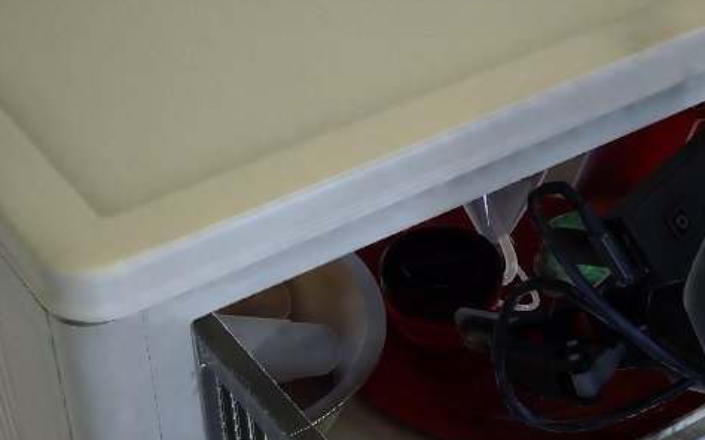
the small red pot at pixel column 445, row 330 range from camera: 85 centimeters
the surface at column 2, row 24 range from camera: 65 centimeters
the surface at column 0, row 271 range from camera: 56 centimeters
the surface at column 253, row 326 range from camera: 81 centimeters
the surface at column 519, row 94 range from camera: 57 centimeters
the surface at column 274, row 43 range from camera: 63 centimeters
